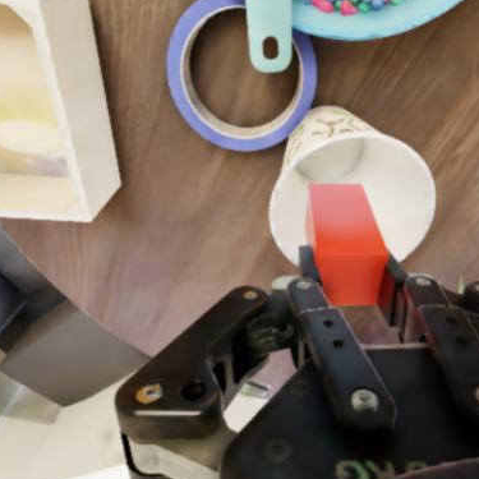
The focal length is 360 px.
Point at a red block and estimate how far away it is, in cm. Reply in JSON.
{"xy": [350, 252], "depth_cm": 14.4}
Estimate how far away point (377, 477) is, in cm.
6.5
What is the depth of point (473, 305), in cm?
12.0
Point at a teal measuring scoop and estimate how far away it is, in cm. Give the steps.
Location: (265, 13)
Edges: (246, 3), (291, 3)
Size in pixels = 291 − 246 = 45 px
True size ≈ 2.1 cm
Depth = focal length × true size ÷ size in pixels = 360 × 2.1 ÷ 45 = 16.8 cm
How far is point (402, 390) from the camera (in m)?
0.084
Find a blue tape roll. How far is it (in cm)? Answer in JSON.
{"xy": [307, 87], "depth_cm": 24.1}
